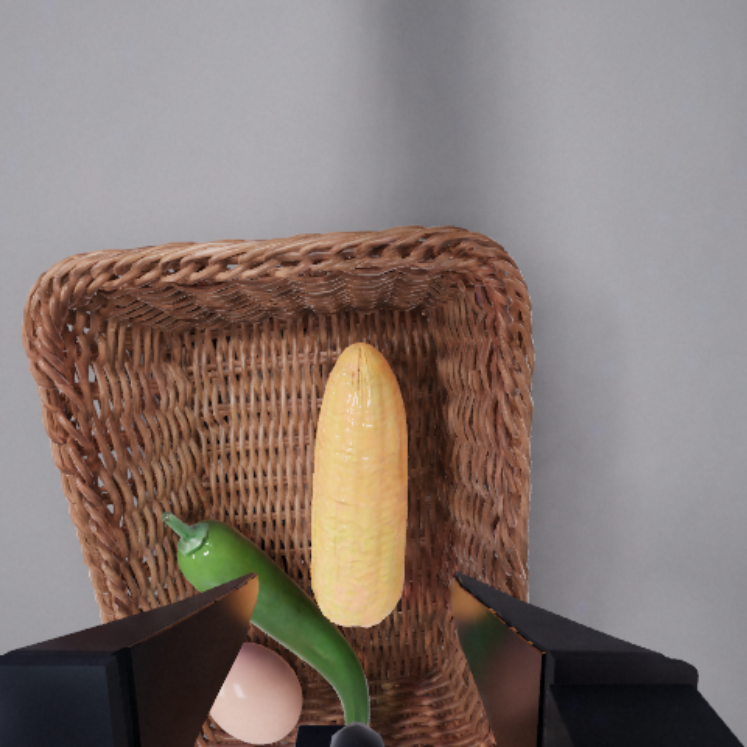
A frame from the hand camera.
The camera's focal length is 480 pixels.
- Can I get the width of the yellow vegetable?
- roughly 4.3 cm
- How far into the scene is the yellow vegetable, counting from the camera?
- roughly 20.2 cm
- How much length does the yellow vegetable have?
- roughly 12.8 cm
